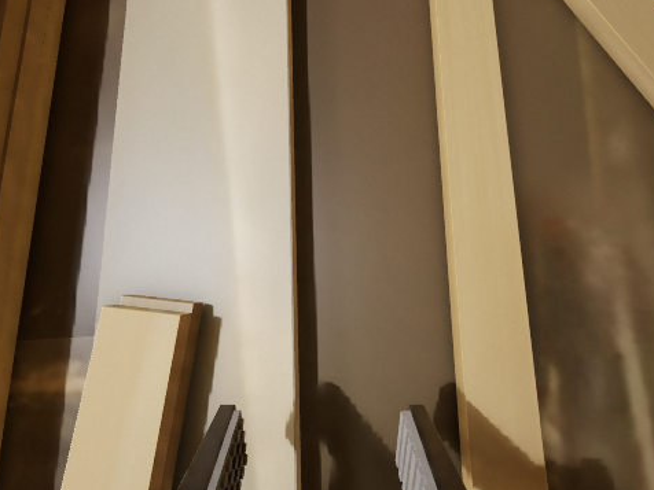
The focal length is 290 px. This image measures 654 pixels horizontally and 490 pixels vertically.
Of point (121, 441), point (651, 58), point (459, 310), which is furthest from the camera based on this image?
point (651, 58)

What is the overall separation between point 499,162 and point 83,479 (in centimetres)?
22.9

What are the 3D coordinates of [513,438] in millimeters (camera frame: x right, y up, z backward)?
(85, -88, -133)

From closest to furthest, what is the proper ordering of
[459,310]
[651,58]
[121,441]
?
1. [121,441]
2. [459,310]
3. [651,58]

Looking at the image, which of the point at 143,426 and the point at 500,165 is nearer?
the point at 143,426

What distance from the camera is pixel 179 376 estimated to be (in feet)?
0.39

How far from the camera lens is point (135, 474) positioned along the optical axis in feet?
0.35

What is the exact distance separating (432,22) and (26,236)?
0.874 feet

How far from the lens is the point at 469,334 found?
14.0cm

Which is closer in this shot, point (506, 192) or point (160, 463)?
point (160, 463)

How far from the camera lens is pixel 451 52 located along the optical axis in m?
0.16

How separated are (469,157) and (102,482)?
8.43 inches

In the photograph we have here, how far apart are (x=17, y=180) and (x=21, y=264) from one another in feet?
0.15

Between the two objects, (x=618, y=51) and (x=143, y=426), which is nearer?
(x=143, y=426)

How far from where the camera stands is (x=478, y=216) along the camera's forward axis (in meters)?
0.15

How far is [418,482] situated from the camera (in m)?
0.07

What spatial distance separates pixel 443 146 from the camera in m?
0.16

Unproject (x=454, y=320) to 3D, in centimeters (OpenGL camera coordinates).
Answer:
(6.4, -3.8, -14.7)

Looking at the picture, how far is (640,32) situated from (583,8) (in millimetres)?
33

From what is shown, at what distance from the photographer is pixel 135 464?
10.6cm

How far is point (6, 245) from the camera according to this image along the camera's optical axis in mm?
144

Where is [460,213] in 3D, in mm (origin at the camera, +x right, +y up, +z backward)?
(69, 17, -149)

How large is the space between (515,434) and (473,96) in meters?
0.17
